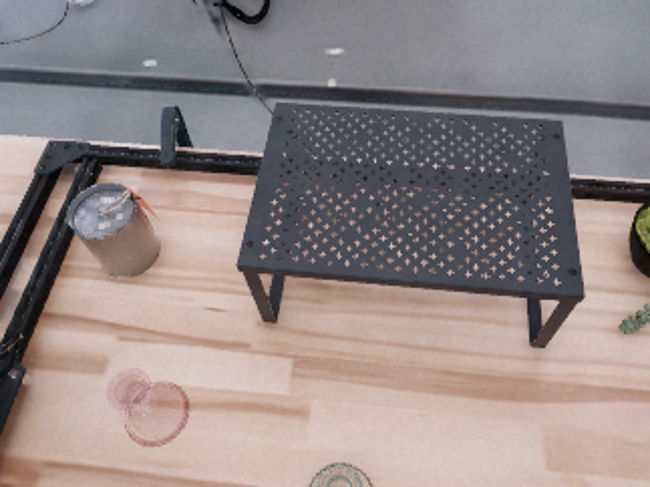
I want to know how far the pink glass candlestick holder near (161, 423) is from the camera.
21.5 inches

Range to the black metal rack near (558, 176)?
21.9 inches

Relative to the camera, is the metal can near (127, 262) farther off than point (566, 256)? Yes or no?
yes

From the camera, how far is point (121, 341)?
24.9 inches

